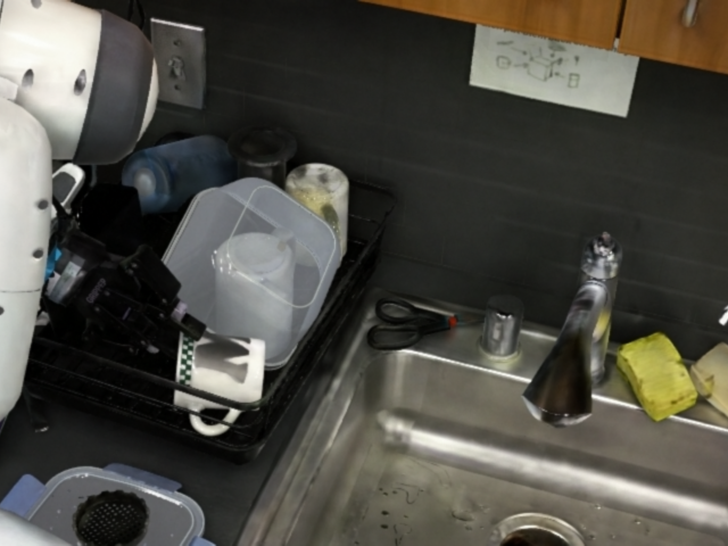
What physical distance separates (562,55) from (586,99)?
0.058m

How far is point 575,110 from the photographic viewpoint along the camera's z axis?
5.039 ft

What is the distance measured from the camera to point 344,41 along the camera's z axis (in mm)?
1571

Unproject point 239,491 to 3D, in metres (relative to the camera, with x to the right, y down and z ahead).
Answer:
(-0.127, 0.223, 1.427)

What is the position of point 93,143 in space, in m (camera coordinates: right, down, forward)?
(-0.174, -0.083, 0.906)

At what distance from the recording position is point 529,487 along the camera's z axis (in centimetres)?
162.5

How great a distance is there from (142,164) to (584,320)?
0.554 meters

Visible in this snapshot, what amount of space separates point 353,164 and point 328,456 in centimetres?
37.3

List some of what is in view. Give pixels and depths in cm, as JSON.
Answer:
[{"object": "black dish rack", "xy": [83, 356], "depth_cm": 139.6}, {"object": "yellow sponge", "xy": [652, 366], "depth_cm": 155.3}, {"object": "black scissors", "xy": [402, 322], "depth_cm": 162.9}, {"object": "sink strainer", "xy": [141, 522], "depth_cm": 136.4}, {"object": "beige sponge", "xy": [716, 378], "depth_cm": 156.7}, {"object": "faucet spout", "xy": [568, 369], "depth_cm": 129.6}]

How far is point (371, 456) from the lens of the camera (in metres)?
1.643

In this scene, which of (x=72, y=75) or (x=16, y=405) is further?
(x=16, y=405)

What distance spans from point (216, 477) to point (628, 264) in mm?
547

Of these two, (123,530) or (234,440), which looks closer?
(123,530)

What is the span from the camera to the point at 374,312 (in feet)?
5.425

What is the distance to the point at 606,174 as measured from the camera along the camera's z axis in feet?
5.160

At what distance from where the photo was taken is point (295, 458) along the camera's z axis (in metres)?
1.461

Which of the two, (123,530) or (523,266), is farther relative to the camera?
(523,266)

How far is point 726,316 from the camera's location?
135.6 centimetres
